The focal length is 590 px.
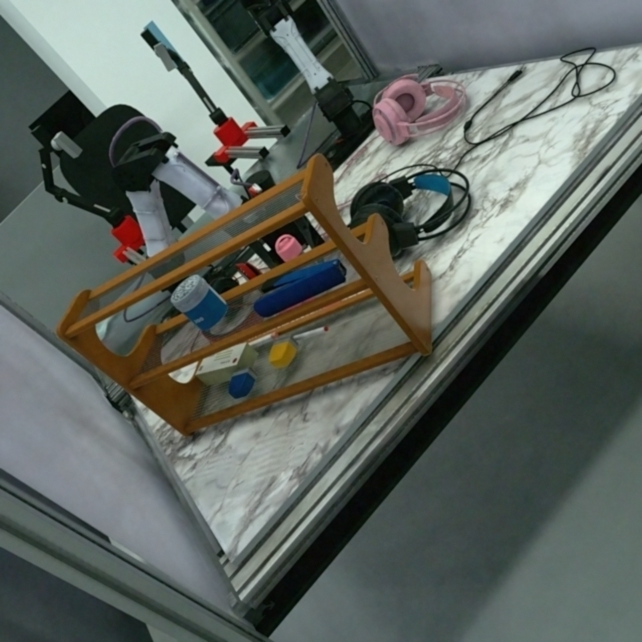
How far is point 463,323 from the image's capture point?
0.877 metres

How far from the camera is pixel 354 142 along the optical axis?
1.557 m

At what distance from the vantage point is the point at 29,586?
0.763m

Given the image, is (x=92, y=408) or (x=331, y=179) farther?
(x=92, y=408)

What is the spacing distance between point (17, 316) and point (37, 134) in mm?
670

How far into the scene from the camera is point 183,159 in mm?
1189

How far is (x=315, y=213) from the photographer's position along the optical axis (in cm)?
70.3

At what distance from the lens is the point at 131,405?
55.90 inches

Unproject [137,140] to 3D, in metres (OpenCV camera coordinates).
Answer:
(-0.817, -0.806, 2.652)

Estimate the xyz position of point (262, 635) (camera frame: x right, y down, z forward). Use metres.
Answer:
(-0.077, 0.412, 0.779)

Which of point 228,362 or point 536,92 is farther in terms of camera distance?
point 536,92

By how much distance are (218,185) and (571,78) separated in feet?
2.352

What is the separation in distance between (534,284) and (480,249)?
108 mm

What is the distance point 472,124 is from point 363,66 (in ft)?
2.350

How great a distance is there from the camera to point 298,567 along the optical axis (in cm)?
83.7

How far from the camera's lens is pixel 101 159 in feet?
8.520

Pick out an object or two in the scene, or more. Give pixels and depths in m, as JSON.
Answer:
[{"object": "pink headphones", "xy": [399, 109], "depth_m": 1.321}, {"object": "wooden rack", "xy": [352, 330], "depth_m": 0.971}, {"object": "black headphone cable", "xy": [470, 121], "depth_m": 1.245}, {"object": "black headphones", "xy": [375, 199], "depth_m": 1.088}, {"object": "jar", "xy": [202, 311], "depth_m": 0.945}]

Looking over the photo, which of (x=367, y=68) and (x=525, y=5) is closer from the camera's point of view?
(x=525, y=5)
